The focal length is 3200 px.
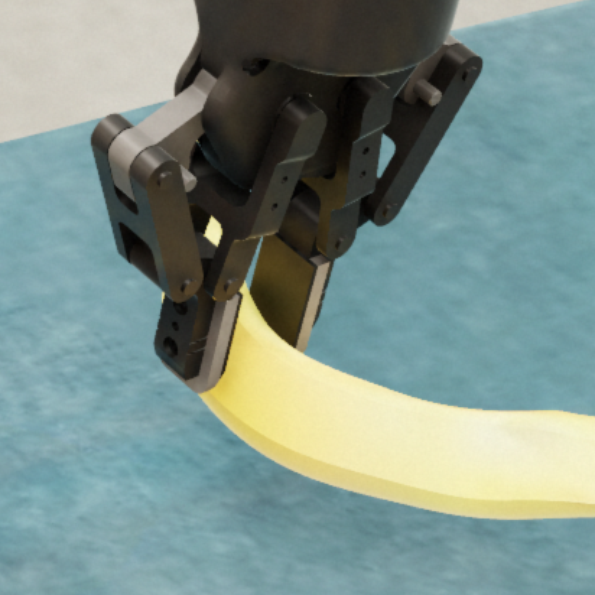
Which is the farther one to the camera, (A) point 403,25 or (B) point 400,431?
(B) point 400,431

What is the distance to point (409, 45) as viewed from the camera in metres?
0.865

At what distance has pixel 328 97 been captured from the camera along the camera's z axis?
90.2cm

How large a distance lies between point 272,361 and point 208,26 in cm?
11.8

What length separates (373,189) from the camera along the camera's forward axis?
0.934m

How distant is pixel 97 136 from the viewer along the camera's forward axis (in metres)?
0.874

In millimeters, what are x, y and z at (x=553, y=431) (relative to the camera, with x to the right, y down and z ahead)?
(74, 39, 927)

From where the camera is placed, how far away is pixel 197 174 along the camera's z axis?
915 mm

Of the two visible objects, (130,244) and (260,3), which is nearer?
(260,3)

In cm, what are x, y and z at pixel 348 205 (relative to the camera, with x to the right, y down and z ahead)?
(1.5, -2.7, 94.0)

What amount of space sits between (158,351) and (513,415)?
10.7cm

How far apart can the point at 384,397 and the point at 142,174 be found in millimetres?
120

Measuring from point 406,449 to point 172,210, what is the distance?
0.361ft

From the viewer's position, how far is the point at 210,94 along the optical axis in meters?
0.872

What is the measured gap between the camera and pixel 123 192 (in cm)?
88.8

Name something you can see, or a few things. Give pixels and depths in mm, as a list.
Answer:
- long yellow fruit (357, 418): 937 mm

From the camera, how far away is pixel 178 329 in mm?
937
